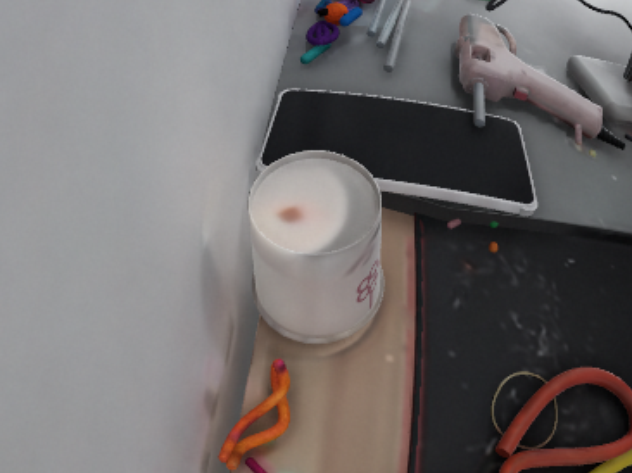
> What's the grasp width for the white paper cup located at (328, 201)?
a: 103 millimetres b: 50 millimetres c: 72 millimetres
b
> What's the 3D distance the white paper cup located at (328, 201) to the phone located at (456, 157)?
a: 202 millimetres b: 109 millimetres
b
